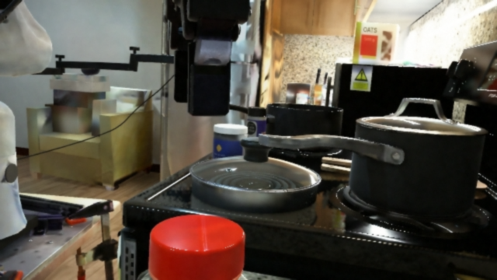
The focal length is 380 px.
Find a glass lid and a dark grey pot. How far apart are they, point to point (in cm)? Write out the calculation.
Glass lid: pixel (285, 183), depth ~ 53.0 cm
Dark grey pot: pixel (390, 159), depth ~ 50.3 cm
Gap across the image ~ 14.1 cm
Depth gap = 53.0 - 50.3 = 2.7 cm
Total distance = sqrt(gap across the image**2 + depth gap**2) = sqrt(14.1**2 + 2.7**2) = 14.4 cm
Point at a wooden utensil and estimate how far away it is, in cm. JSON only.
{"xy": [331, 169], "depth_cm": 75.2}
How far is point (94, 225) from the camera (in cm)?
87.4
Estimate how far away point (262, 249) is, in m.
0.468
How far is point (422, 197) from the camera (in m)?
0.496
